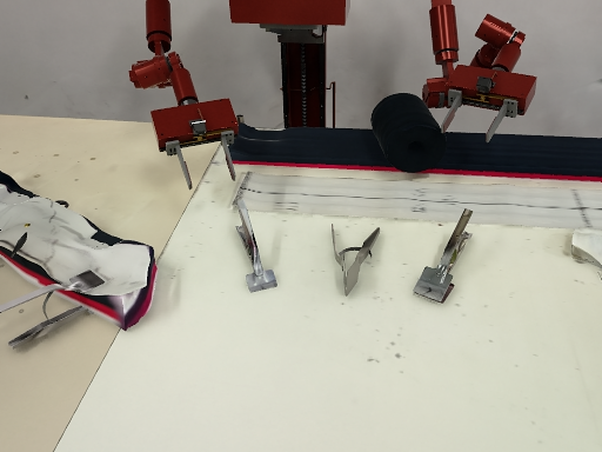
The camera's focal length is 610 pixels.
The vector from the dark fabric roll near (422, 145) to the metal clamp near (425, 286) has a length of 0.4m.
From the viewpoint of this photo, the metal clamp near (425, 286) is 1.1m away.
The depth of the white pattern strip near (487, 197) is 1.3m.
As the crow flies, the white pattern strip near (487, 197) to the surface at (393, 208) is 0.2m.
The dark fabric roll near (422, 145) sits 1.3m from the camera.
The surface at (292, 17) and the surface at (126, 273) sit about 0.9m from each other.
